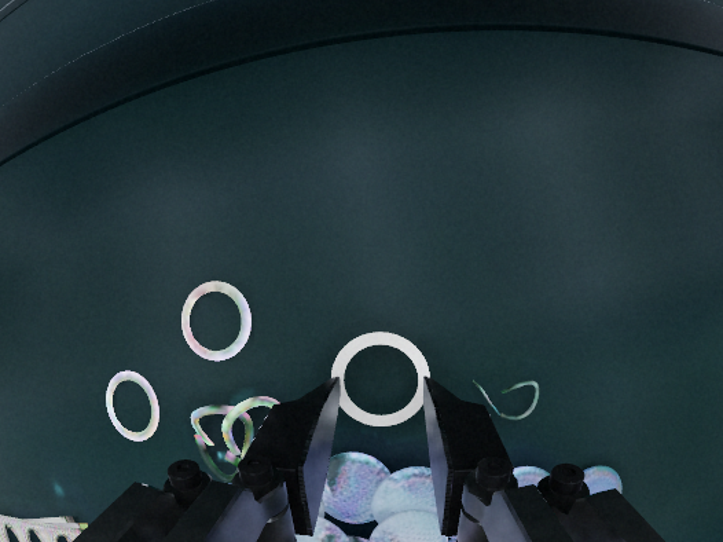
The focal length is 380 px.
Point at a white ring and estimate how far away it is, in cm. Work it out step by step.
Position in the image: (370, 418)
Edge pixels: (341, 391), (427, 365)
Span in the image = √((427 − 341)² + (391 − 365)²) = 90 px
Actual span ≈ 3.0 cm
Depth = focal length × actual span ÷ span in the image = 380 × 3.0 ÷ 90 = 12.7 cm
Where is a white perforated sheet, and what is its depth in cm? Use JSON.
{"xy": [50, 538], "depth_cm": 11.8}
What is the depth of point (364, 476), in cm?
13.2
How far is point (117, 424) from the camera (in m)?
0.14
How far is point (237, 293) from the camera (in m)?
0.15
